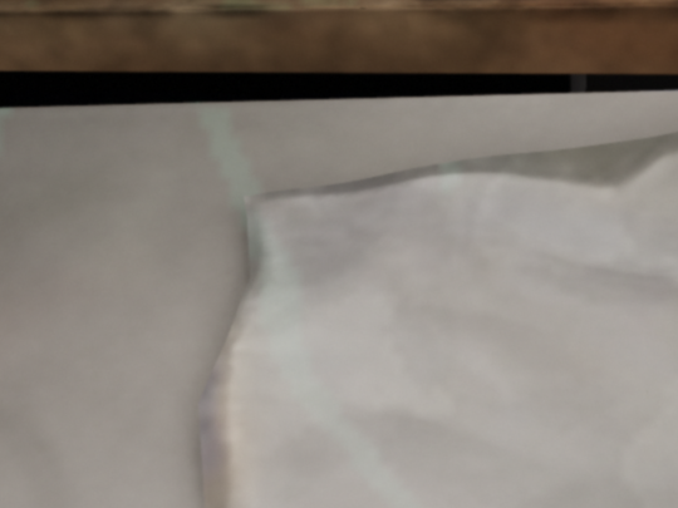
Input: the depth at the point at x=8, y=33?
1) 24 cm
2) 52 cm
3) 11 cm
Output: 2
Input: So how far away from us is the point at x=583, y=14 in this picture?
1) 76 cm
2) 46 cm
Output: 2
Input: Range to the point at x=138, y=63?
1) 30 cm
2) 51 cm
Output: 2
Input: Quick one: depth of the point at x=374, y=319?
1) 53 cm
2) 30 cm
Output: 2
Input: Where along the depth axis is the point at x=152, y=321, counting from the camera?
1) 31 cm
2) 51 cm
3) 141 cm
4) 85 cm
Output: 1
Input: Estimate how far from the lens the point at x=134, y=412 is.
1) 117 cm
2) 29 cm
3) 235 cm
4) 58 cm
Output: 2
Input: depth of the point at x=104, y=197
1) 35 cm
2) 50 cm
3) 24 cm
4) 74 cm
Output: 1
